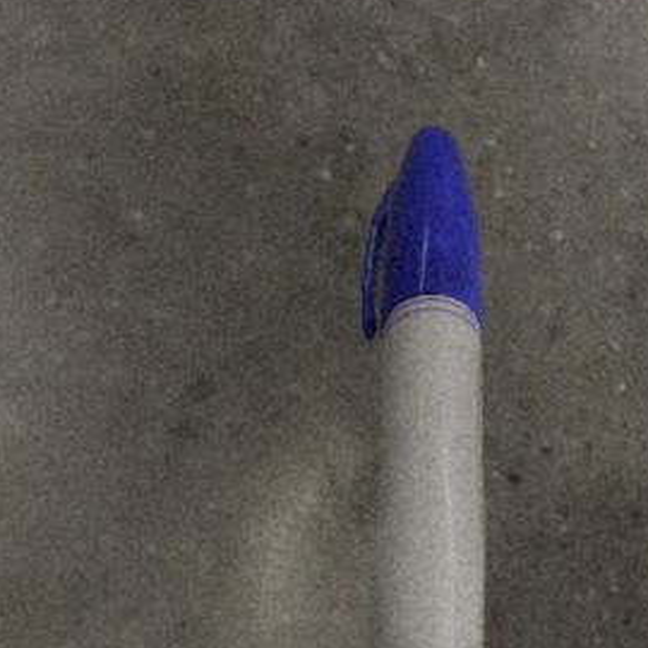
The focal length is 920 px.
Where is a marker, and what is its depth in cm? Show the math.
Pixel: (442, 550)
Opposite edges: (372, 579), (484, 579)
Size in the image = 484 − 372 = 112 px
Physical size ≈ 1.5 cm
Depth = focal length × physical size / size in the image = 920 × 1.5 / 112 = 12.3 cm
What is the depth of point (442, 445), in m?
0.132
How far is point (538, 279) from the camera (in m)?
0.259
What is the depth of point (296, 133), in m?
0.239
